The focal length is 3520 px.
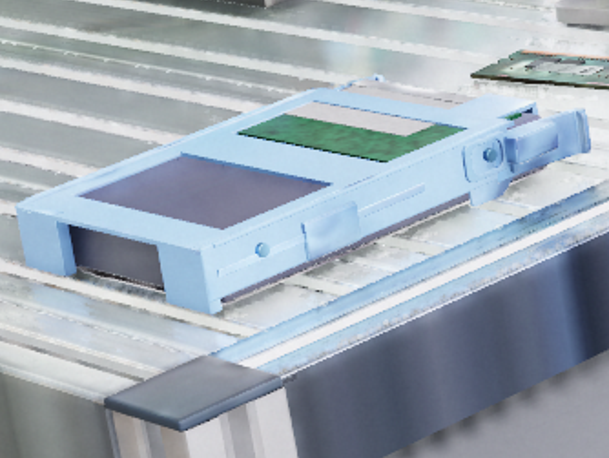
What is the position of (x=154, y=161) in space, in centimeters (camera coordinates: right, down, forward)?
(-5.3, -2.4, 123.8)

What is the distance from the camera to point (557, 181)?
3.990ft

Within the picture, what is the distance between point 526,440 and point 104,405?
0.683 metres

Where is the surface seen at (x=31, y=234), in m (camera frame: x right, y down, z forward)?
(-0.093, 0.002, 1.212)

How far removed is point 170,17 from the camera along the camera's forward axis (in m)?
1.531

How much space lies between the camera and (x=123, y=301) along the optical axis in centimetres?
118.7

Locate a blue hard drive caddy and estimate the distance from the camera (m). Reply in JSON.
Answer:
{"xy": [329, 148], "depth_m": 1.218}

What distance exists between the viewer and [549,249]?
115.0cm

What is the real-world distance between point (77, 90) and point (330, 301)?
0.330m

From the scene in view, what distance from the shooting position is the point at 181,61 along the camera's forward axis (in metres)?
1.457

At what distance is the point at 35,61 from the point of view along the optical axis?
4.918ft

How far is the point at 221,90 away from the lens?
4.605 ft

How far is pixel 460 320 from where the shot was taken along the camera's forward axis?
3.687 ft

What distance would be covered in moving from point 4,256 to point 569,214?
0.675 feet
